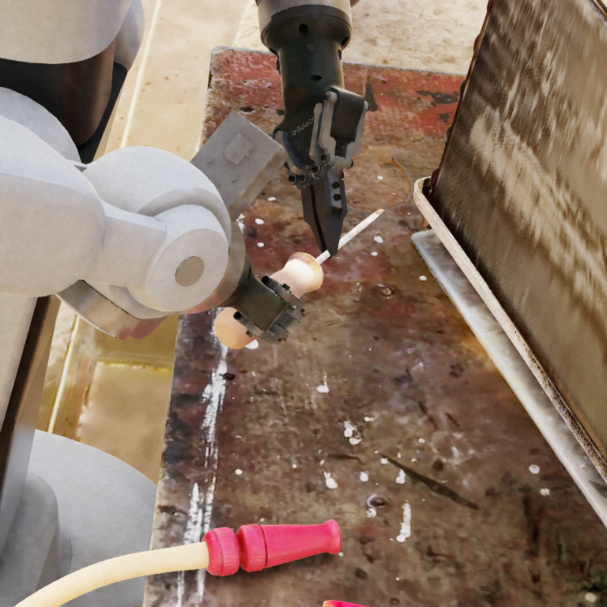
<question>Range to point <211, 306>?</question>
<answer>roughly 1.17 metres</answer>
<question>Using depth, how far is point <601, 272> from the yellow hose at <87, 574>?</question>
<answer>roughly 0.43 metres</answer>
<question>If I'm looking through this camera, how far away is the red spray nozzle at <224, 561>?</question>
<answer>roughly 1.32 metres</answer>
